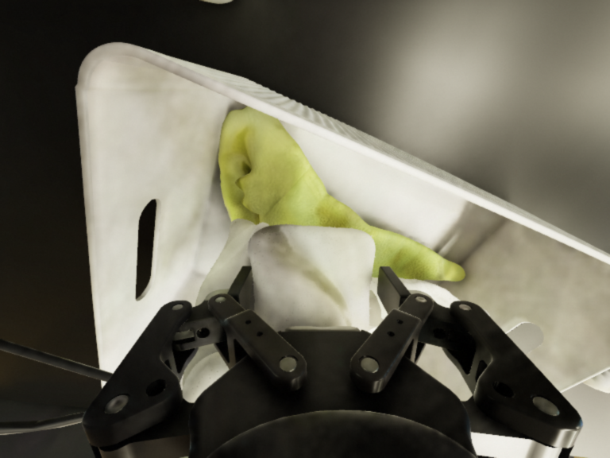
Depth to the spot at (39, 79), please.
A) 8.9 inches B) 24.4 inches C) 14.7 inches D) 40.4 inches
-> A
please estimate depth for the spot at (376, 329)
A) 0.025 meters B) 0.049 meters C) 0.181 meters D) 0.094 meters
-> D
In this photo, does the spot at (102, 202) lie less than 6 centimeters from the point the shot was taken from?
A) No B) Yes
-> A
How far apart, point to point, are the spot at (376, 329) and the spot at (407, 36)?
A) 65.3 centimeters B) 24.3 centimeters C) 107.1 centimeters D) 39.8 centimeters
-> B
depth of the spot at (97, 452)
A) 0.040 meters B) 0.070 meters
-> B
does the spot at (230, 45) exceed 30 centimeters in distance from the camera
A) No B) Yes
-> A
